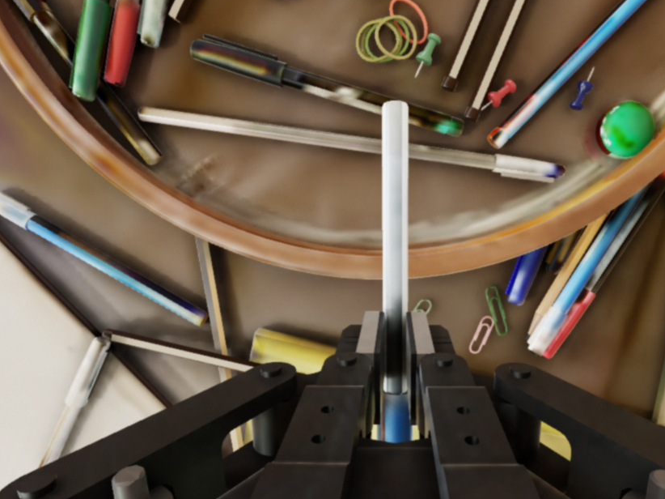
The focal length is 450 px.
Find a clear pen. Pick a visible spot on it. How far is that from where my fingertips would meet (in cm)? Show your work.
Where the fingertips would meet: at (395, 346), depth ~ 15.3 cm
Clear pen: at (393, 119), depth ~ 14.5 cm
Ahead = object depth - fingertip depth = 14.5 - 15.3 = -0.8 cm
Right of the fingertips ~ -0.1 cm
Down from the fingertips ~ -7.5 cm
Straight-line distance = sqrt(ahead**2 + right**2 + down**2) = sqrt((-0.8)**2 + (-0.1)**2 + (-7.5)**2) = 7.5 cm
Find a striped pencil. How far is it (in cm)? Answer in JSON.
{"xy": [507, 35], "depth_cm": 23.1}
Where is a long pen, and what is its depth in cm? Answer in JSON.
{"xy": [216, 126], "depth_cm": 23.7}
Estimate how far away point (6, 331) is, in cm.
26.7
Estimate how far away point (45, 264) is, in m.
0.28
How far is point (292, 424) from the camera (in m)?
0.08
